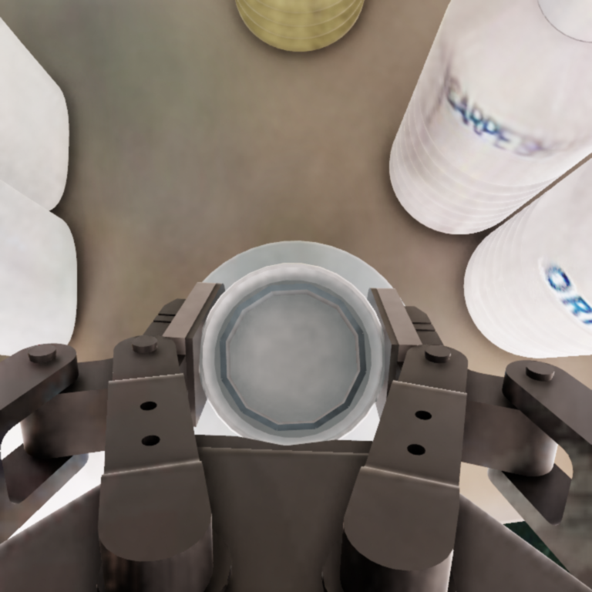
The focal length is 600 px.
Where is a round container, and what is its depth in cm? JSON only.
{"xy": [247, 304], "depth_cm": 13.8}
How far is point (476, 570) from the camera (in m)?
0.070
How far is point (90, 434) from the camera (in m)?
0.116
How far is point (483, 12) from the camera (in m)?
0.220
